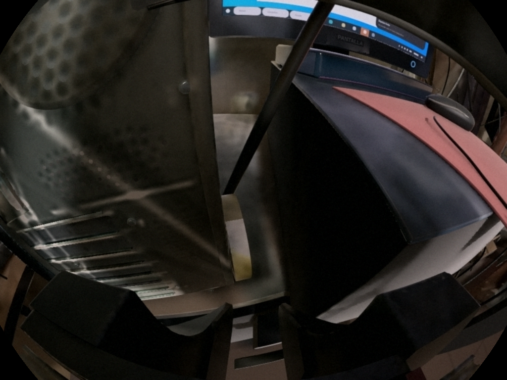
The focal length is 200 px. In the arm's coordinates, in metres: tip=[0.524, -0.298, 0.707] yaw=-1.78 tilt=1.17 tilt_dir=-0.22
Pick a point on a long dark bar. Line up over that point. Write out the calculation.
Long dark bar: at (291, 65)
Going straight down, the gripper lands at: (248, 346)
Gap right in the picture ≈ 0.023 m
Gap up in the picture ≈ 0.116 m
Picture right, in the arm's axes = (cos(yaw), sin(yaw)) = (cos(-1.78), sin(-1.78)) = (-0.208, -0.978)
Picture up, in the arm's axes = (-sin(yaw), cos(yaw)) = (0.978, -0.208)
Move = gap right · picture right + gap up · picture up = 0.023 · (-0.208, -0.978) + 0.116 · (0.978, -0.208) = (0.109, -0.047) m
New position = tip + move = (0.524, -0.298) + (0.109, -0.047) = (0.633, -0.345) m
Distance to move = √(0.109² + (-0.047)²) = 0.119 m
Lined up to begin with (within 0.02 m)? 0.119 ≥ 0.02, so no
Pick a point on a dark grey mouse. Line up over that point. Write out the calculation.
Dark grey mouse: at (444, 106)
Going straight down, the gripper lands at: (248, 346)
Gap right in the picture ≈ 0.267 m
Gap up in the picture ≈ 0.169 m
Picture right, in the arm's axes = (cos(yaw), sin(yaw)) = (cos(-1.78), sin(-1.78)) = (-0.208, -0.978)
Picture up, in the arm's axes = (-sin(yaw), cos(yaw)) = (0.978, -0.208)
Move = gap right · picture right + gap up · picture up = 0.267 · (-0.208, -0.978) + 0.169 · (0.978, -0.208) = (0.110, -0.296) m
New position = tip + move = (0.524, -0.298) + (0.110, -0.296) = (0.634, -0.594) m
Distance to move = √(0.110² + (-0.296)²) = 0.316 m
Lined up to begin with (within 0.02 m)? 0.316 ≥ 0.02, so no
